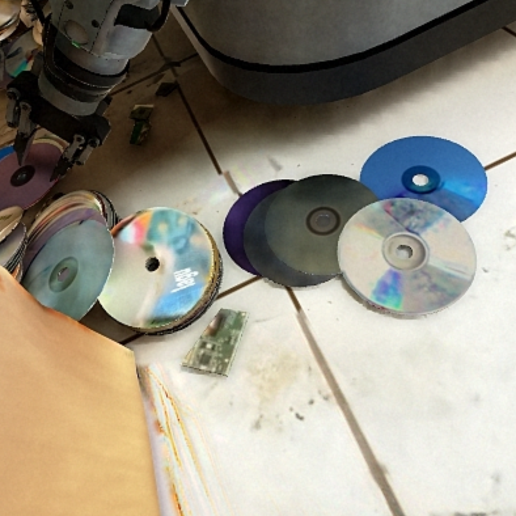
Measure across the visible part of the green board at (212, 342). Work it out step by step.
Real size ≈ 5.8 cm
Opposite edges: (203, 370), (225, 309)
Size in the image = √((225 − 203)² + (370 − 309)²) = 65 px
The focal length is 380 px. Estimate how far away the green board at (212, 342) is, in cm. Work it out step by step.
Depth = focal length × real size / size in the image = 380 × 5.8 / 65 = 33.9 cm
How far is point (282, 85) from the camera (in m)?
0.39
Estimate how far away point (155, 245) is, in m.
0.37
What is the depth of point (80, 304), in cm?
33.1
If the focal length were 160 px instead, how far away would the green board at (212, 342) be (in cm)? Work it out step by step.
Depth = focal length × real size / size in the image = 160 × 5.8 / 65 = 14.3 cm
